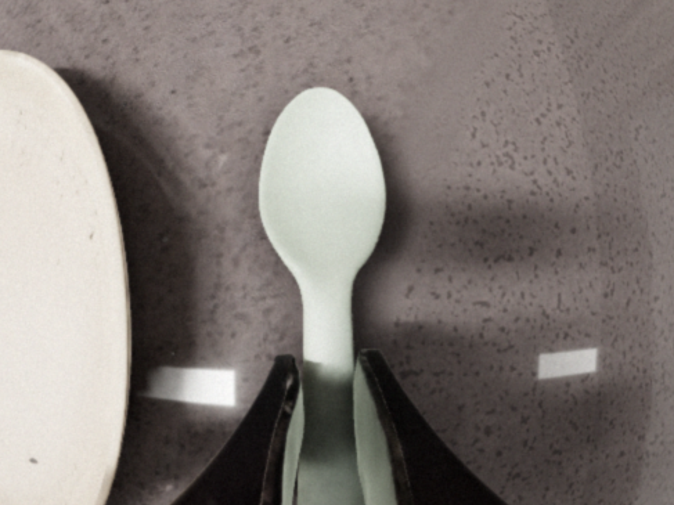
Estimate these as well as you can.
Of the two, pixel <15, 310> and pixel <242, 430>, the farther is pixel <15, 310>.
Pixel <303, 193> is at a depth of 10.2 centimeters.
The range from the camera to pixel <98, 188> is 9.4 centimeters.
